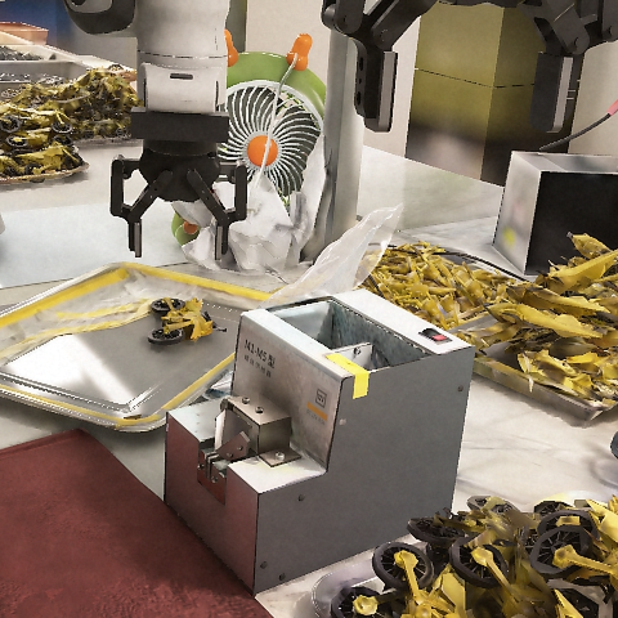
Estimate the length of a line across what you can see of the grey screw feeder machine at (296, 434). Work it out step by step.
Actual span ≈ 24.0 cm
Edges: (163, 489), (473, 363)
Apparent span = sqrt((473 - 163)^2 + (489 - 363)^2) = 335 px
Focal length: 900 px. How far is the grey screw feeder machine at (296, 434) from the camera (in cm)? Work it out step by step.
Distance = focal length * actual span / apparent span = 900 * 24.0 / 335 = 64.5 cm
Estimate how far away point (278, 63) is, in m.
1.212
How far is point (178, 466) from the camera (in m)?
0.641
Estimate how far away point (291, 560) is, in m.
0.588
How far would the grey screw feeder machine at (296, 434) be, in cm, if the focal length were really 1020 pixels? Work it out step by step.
Distance = focal length * actual span / apparent span = 1020 * 24.0 / 335 = 73.1 cm
